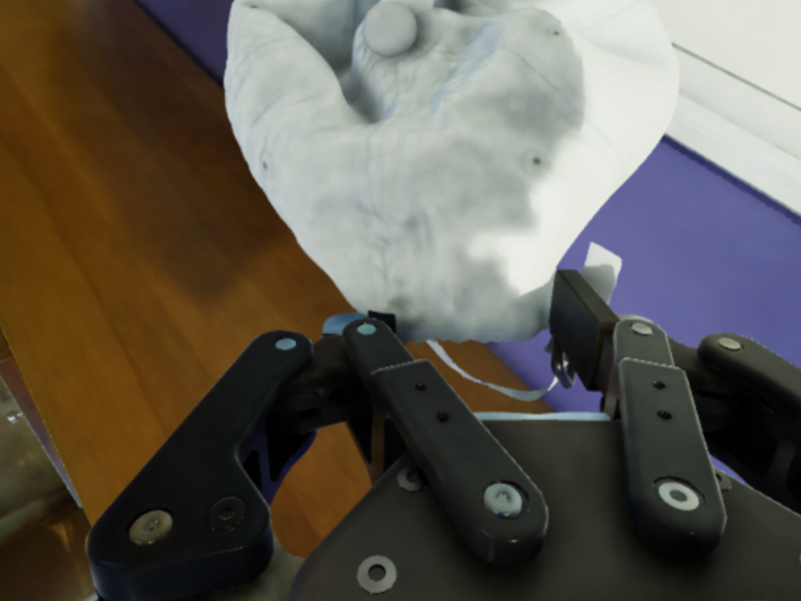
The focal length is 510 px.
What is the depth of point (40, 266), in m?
0.514
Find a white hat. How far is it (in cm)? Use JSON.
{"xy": [488, 66], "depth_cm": 13.1}
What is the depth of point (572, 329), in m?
0.150
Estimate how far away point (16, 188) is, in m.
0.580
